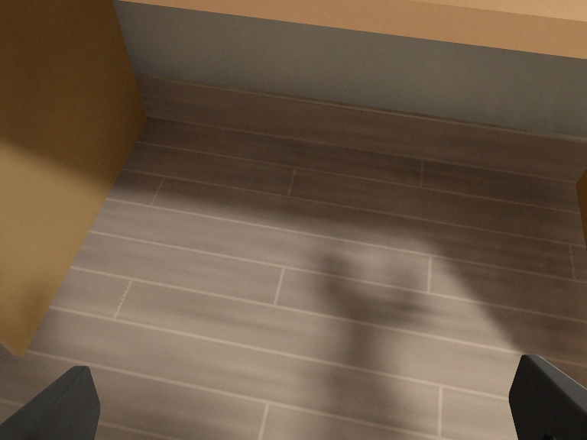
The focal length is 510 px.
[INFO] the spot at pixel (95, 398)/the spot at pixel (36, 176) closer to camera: the spot at pixel (95, 398)
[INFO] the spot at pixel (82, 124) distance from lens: 39 in
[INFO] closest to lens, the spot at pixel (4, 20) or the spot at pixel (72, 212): the spot at pixel (4, 20)
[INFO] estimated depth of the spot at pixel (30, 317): 36 in
